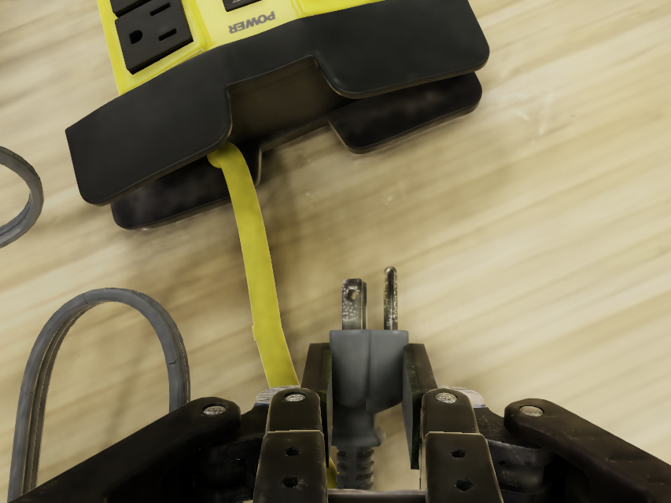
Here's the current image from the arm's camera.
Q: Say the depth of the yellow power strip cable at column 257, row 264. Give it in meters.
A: 0.193 m
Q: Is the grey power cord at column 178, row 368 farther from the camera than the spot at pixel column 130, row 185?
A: no
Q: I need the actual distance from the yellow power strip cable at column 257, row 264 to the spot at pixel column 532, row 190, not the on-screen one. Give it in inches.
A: 4.4 in
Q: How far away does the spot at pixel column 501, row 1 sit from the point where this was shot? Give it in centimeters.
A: 24.6 cm
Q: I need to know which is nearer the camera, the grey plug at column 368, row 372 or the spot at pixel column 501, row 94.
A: the grey plug at column 368, row 372
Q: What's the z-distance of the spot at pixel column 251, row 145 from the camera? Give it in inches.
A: 9.0 in
